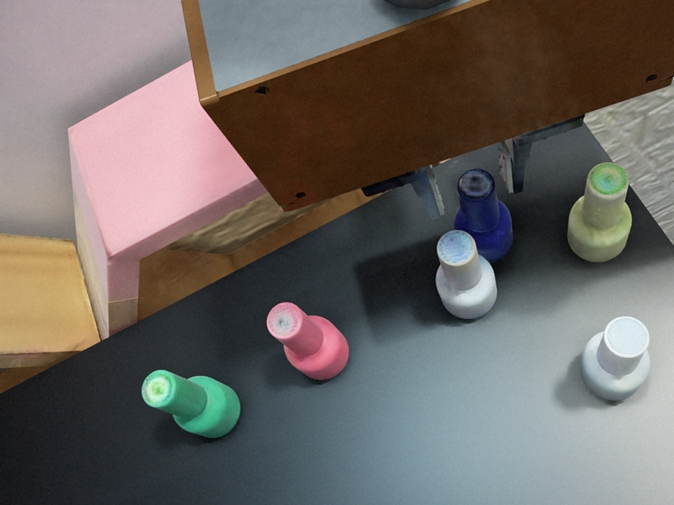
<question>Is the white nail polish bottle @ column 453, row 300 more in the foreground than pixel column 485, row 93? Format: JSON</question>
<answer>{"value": false}</answer>
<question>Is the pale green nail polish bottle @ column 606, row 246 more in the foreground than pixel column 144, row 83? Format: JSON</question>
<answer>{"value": true}</answer>
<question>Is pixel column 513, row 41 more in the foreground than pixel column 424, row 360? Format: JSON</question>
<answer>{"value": true}</answer>
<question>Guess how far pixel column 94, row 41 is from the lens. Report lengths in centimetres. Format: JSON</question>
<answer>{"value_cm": 41.9}</answer>
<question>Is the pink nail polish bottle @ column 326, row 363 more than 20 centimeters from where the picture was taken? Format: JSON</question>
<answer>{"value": true}</answer>
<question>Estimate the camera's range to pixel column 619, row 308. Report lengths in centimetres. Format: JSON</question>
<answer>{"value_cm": 40.0}</answer>
